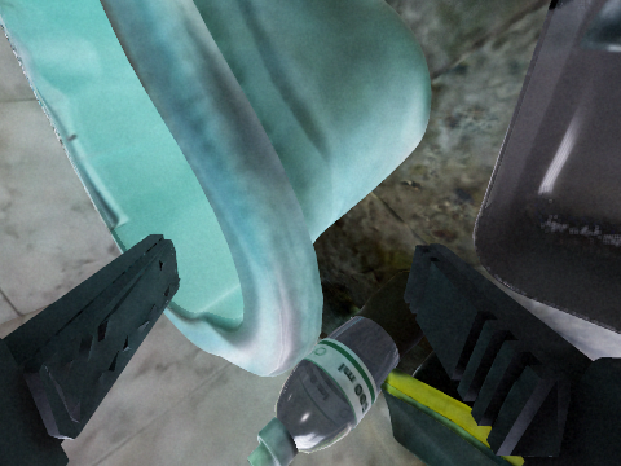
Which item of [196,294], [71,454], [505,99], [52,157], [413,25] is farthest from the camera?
[52,157]

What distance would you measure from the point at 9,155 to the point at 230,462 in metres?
0.503

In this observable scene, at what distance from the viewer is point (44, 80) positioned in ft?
0.980

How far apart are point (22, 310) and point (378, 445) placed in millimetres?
584

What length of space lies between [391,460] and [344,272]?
0.716 feet

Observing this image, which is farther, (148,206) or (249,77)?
(148,206)

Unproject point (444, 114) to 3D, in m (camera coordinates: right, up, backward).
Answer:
(0.115, 0.104, -0.240)

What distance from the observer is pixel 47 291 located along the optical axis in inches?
17.04

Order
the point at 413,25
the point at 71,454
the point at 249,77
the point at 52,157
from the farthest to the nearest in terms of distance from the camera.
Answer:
the point at 52,157 → the point at 71,454 → the point at 413,25 → the point at 249,77

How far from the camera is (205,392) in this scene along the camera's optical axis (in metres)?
0.317

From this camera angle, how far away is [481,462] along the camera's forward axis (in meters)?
0.173

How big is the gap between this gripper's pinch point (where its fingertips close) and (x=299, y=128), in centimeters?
4.4

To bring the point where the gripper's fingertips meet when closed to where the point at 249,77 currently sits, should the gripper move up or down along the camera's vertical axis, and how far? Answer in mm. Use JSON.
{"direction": "up", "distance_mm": 53}

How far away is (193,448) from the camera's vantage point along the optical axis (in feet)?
0.878

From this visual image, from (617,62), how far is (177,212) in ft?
1.393

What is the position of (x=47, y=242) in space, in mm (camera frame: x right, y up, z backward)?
(-444, -16, -412)

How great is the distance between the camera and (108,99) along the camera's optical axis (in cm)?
33.0

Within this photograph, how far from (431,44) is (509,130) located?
9.4 cm

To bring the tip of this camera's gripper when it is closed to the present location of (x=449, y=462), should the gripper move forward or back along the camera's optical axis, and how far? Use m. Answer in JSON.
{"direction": "forward", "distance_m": 0.131}

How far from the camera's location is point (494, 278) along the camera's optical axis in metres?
0.264

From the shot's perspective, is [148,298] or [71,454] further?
[71,454]

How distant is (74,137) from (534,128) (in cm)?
49.7

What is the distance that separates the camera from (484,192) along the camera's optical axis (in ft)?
0.794

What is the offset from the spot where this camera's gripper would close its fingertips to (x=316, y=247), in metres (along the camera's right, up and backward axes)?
(0.011, -0.015, -0.367)

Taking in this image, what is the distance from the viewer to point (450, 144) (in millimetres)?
245

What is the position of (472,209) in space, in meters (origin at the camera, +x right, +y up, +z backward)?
(0.147, 0.022, -0.253)
